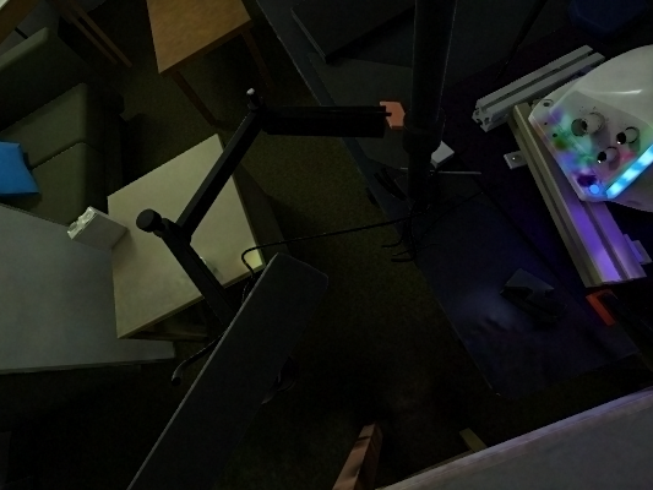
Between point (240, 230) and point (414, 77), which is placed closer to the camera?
point (414, 77)

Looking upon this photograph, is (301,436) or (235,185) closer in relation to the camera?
(235,185)

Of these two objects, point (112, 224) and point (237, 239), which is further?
point (112, 224)

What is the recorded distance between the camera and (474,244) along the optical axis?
450 mm

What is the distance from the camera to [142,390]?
1262mm

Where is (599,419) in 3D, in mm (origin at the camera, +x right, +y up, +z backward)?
(303, -195, -333)

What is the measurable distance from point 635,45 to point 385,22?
1.460 feet

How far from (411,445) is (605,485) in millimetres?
790

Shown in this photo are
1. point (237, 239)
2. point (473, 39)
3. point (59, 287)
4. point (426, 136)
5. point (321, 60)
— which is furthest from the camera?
point (59, 287)

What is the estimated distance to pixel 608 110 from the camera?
0.333m

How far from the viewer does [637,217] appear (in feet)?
1.323

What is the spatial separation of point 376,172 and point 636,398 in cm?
44.6

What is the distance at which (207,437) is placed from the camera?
129 mm

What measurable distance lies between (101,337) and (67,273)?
0.907 feet

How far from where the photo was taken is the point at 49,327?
87.9cm

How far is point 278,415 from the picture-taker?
1.098m

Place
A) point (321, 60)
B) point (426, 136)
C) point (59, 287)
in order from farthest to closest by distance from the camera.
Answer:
point (59, 287), point (321, 60), point (426, 136)

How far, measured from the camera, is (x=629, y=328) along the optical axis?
351 millimetres

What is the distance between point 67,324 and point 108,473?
0.751 m

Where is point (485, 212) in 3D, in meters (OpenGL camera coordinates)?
(0.251, 0.052, -0.464)

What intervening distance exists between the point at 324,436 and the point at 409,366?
0.409 meters

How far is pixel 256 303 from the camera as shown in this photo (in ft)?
0.464

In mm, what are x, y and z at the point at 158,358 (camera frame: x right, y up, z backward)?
(-744, -500, -1193)
